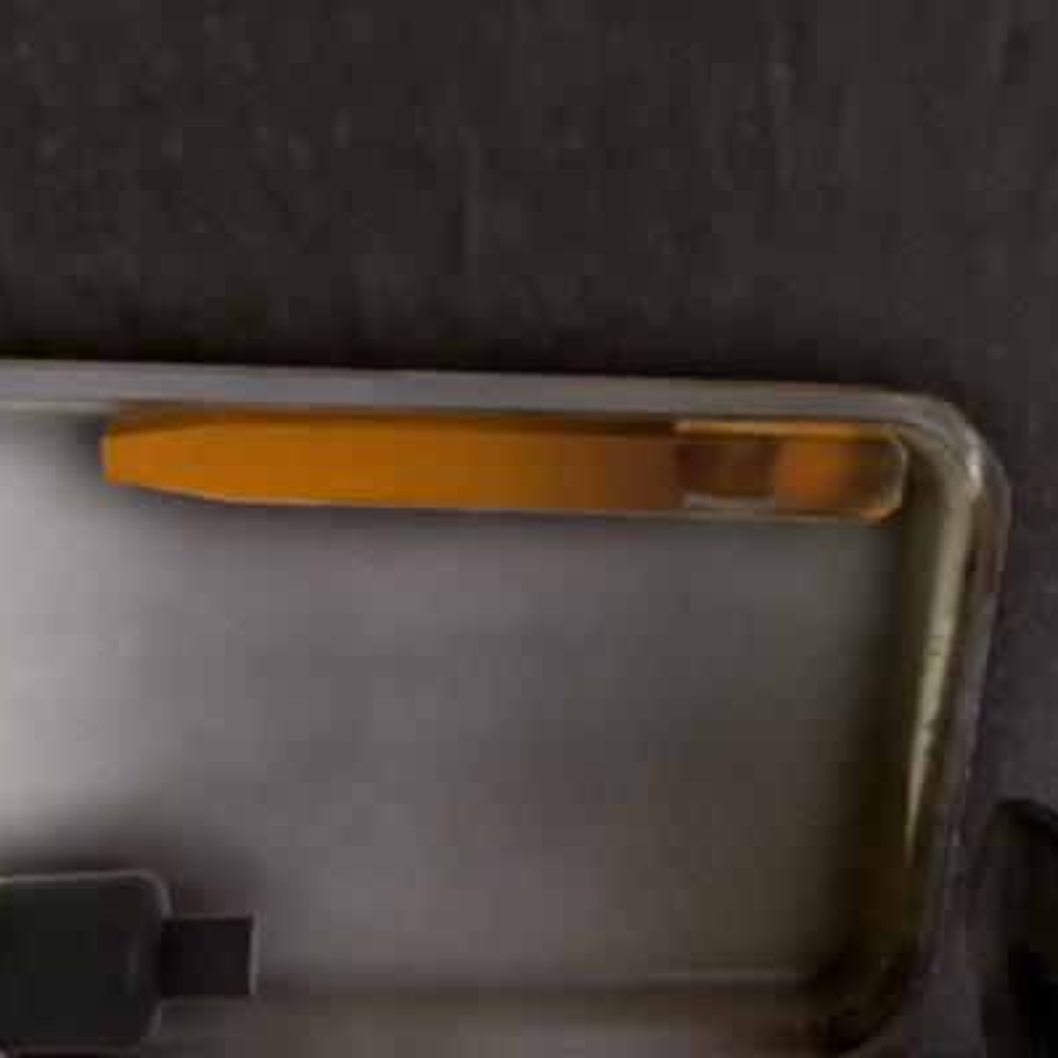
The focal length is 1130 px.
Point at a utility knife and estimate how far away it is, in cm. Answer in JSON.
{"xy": [651, 464], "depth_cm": 12.8}
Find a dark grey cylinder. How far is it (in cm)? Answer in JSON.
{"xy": [48, 985], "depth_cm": 12.8}
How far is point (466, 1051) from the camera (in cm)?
15.0
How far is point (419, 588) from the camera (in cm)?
14.0
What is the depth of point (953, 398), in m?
0.141
